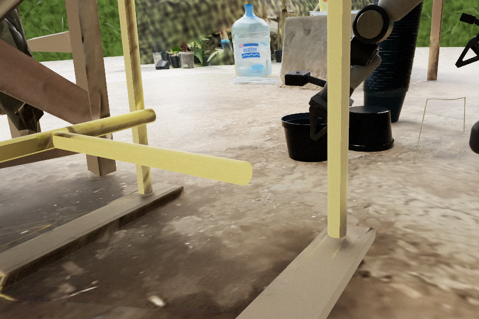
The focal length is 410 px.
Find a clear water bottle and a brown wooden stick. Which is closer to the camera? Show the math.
Clear water bottle: at (253, 60), depth ≈ 272.6 cm
Brown wooden stick: at (433, 70), depth ≈ 227.7 cm
Compare the depths: 227.7 < 272.6
Answer: brown wooden stick
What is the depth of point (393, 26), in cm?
117.9
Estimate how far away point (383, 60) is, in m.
1.220
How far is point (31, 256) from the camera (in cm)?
54.1
